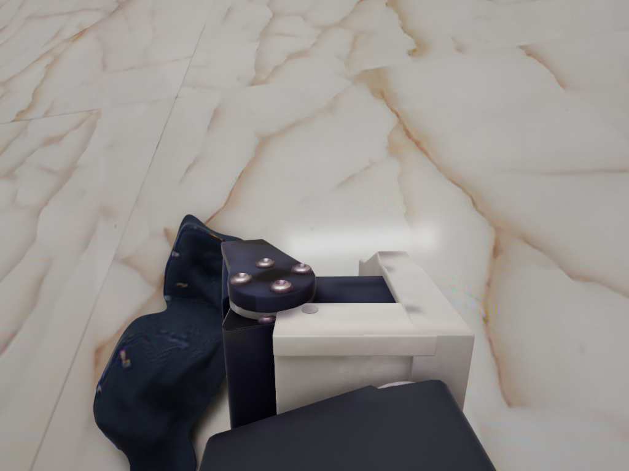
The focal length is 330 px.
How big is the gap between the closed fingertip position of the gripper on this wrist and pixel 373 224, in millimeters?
176

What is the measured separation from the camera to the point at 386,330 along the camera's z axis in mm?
63

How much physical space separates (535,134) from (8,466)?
524mm

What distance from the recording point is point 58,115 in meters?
0.50

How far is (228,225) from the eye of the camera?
329mm

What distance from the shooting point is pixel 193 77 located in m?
0.49

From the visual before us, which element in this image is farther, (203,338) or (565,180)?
(565,180)

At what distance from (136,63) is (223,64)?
0.17 m

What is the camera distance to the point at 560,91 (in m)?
0.34

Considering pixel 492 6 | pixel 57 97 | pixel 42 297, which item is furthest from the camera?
pixel 57 97

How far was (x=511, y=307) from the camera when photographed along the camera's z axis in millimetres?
242

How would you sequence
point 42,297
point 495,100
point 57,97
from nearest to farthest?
point 42,297 < point 495,100 < point 57,97

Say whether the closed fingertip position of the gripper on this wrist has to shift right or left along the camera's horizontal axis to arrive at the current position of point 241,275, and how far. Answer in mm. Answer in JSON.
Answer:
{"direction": "left", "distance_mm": 19}

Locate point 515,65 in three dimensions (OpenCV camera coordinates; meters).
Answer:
(0.228, -0.193, 0.377)

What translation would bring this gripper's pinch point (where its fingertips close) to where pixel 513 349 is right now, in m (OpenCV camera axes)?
(0.134, 0.064, 0.093)

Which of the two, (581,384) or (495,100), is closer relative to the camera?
(581,384)

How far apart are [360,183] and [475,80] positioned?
19.2cm

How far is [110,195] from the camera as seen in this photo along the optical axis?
15.14 inches

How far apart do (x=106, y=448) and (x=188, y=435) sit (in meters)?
0.06

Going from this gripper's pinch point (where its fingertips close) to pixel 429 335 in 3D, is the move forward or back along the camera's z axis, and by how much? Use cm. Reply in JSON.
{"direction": "back", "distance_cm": 7.2}

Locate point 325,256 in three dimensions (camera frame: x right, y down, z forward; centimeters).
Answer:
(0.9, 1.8, 29.2)

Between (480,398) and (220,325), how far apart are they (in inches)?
7.71

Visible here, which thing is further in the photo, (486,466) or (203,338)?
(203,338)

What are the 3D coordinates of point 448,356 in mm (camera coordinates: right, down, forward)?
(26, 23, 63)

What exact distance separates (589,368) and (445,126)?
0.803 ft

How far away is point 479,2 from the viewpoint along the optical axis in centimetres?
45.6

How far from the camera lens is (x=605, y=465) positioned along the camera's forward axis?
0.19m
